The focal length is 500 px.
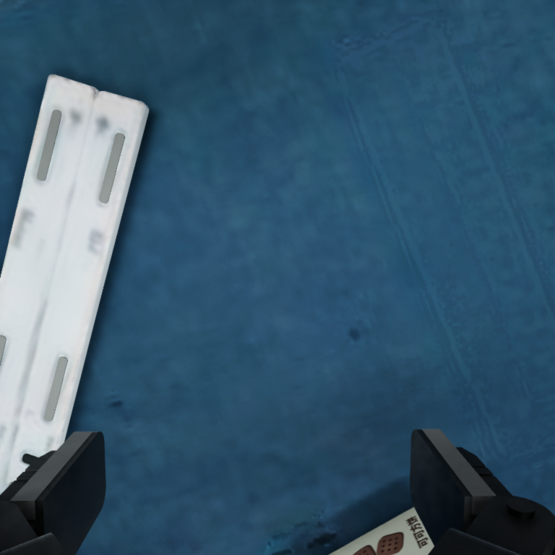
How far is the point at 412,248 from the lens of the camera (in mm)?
322

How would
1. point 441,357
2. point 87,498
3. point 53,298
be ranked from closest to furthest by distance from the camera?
point 87,498 < point 53,298 < point 441,357

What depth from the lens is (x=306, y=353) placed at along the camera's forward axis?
32.9 centimetres

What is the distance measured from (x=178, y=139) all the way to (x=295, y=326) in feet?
0.463

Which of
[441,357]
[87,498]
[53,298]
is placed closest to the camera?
[87,498]

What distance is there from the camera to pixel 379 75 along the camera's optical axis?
311mm

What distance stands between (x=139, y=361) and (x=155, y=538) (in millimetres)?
125

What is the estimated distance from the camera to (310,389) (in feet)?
1.088

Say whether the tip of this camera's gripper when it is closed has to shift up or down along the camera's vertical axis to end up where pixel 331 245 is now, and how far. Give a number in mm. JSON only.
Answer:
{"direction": "up", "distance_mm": 72}

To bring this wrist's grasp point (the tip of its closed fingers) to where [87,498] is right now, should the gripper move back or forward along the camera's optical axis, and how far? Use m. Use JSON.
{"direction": "back", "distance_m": 0.020}

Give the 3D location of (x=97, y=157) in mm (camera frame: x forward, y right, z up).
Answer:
(299, -109, 73)

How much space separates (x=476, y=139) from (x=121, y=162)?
0.728 feet

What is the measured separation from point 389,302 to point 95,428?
21.4cm

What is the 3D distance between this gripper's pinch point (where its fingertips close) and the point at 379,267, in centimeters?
20.1

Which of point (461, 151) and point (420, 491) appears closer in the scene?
point (420, 491)

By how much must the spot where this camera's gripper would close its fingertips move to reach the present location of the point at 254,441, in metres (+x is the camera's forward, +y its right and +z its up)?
(0.190, -0.010, -0.059)

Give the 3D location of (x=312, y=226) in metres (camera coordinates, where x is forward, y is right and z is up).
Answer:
(0.320, 0.023, 0.033)

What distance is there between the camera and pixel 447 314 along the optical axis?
1.072ft

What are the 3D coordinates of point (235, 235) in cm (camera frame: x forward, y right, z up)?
(32.0, -2.7, 2.7)

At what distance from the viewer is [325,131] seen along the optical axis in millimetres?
314

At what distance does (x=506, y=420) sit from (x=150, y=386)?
9.47 inches

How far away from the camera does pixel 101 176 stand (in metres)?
0.301

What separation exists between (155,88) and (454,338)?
25.1cm

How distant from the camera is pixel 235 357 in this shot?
329 mm

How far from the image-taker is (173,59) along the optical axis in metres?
0.309

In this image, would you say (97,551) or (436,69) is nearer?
(436,69)

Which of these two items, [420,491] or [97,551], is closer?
[420,491]
